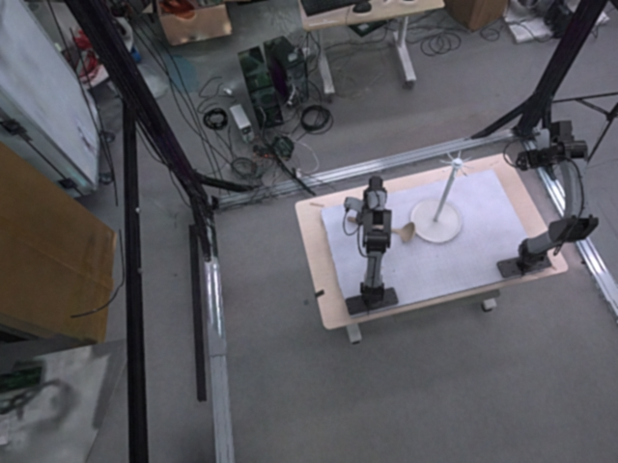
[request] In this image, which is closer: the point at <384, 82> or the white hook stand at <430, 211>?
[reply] the white hook stand at <430, 211>
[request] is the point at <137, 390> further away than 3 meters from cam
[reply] no
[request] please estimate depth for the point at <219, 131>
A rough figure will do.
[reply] 3.0 meters
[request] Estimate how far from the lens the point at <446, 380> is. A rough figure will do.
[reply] 2.2 meters
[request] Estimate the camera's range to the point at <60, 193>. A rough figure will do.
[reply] 2.3 meters
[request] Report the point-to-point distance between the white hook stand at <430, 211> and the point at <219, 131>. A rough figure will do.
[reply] 1.7 meters
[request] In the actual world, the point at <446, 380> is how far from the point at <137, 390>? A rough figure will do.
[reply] 1.5 meters
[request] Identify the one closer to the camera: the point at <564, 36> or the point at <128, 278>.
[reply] the point at <128, 278>
